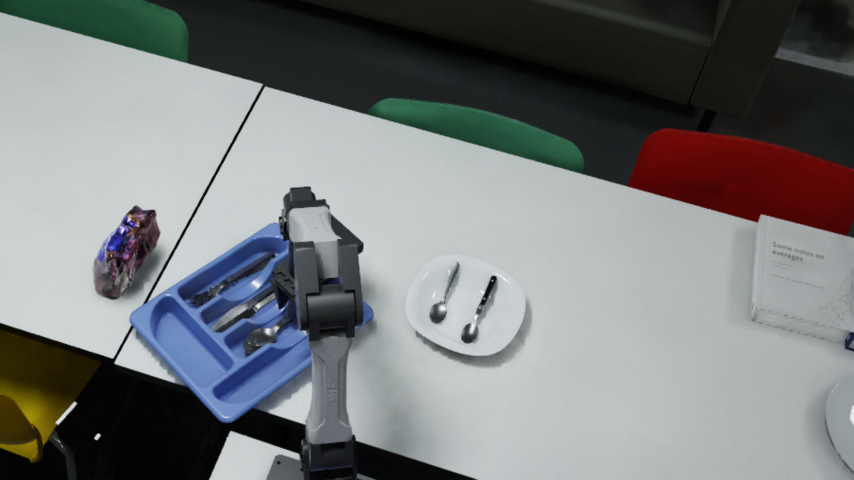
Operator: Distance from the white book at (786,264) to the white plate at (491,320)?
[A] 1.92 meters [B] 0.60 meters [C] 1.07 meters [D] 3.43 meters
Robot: B
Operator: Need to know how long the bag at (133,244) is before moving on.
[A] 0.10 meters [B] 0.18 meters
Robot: B
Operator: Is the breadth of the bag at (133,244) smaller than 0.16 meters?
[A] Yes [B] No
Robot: A
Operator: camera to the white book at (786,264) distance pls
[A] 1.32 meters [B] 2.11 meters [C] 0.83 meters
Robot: B
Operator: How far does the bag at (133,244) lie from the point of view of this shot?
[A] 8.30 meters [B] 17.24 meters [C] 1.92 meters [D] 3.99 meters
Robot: C
